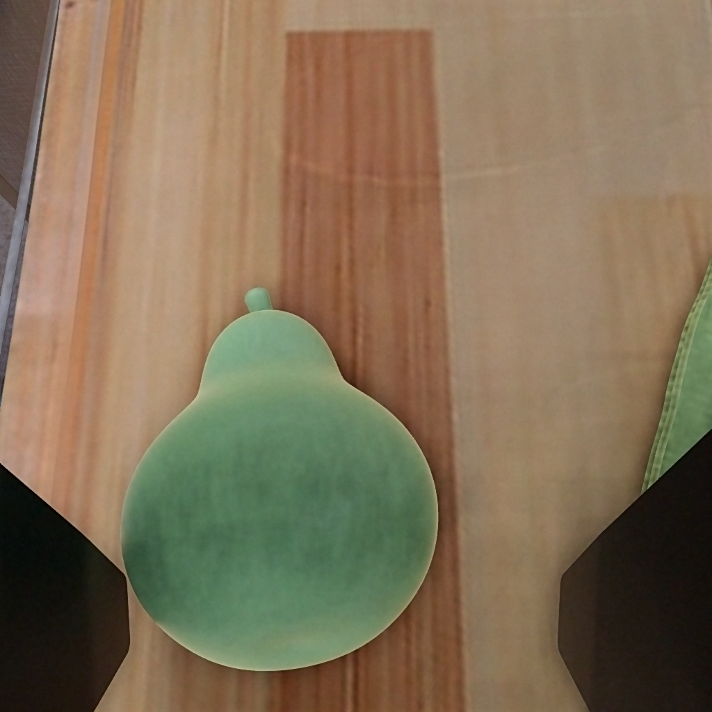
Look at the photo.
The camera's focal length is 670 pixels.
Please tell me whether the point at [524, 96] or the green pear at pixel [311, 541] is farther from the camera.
The point at [524, 96]
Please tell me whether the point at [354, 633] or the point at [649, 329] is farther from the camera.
The point at [649, 329]
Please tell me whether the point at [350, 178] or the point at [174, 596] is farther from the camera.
The point at [350, 178]
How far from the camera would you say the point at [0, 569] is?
Around 2.5 inches
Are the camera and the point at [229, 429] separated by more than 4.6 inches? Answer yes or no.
No
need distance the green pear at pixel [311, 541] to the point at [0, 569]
Around 1.2 inches
